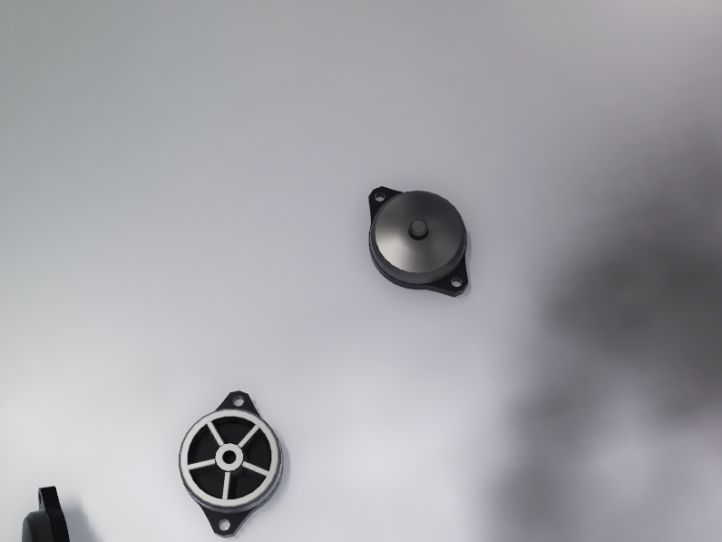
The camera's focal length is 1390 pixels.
Question: Range to the spot at (194, 446)?
Answer: roughly 25.5 cm

Question: how far apart the spot at (278, 469) and the spot at (194, 446)
Answer: roughly 1.6 cm

Question: What distance is there between the spot at (197, 438) and the spot at (208, 461)?
Answer: roughly 0.5 cm

Question: please estimate depth for the spot at (208, 461)
Answer: roughly 25.2 cm

